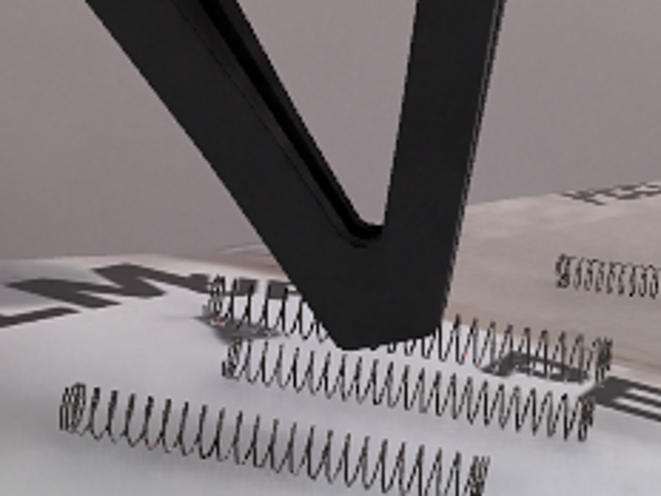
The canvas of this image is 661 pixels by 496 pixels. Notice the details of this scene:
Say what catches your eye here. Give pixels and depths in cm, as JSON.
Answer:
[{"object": "grey spring", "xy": [605, 363], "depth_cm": 26.8}]

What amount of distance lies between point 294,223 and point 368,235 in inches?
0.63

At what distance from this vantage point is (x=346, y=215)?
277 mm

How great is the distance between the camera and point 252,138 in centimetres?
26.1

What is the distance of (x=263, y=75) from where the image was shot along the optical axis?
0.909 feet

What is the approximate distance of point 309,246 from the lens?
26.6cm

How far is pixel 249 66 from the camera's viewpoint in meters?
0.277

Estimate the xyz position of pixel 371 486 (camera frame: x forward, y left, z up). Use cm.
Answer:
(26.1, -0.6, -3.2)

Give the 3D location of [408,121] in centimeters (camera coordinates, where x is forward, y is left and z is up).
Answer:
(25.8, -1.0, 1.7)

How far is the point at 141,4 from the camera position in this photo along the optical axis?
0.252 meters

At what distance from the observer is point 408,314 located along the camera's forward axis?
0.267 m

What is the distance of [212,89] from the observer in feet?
0.846
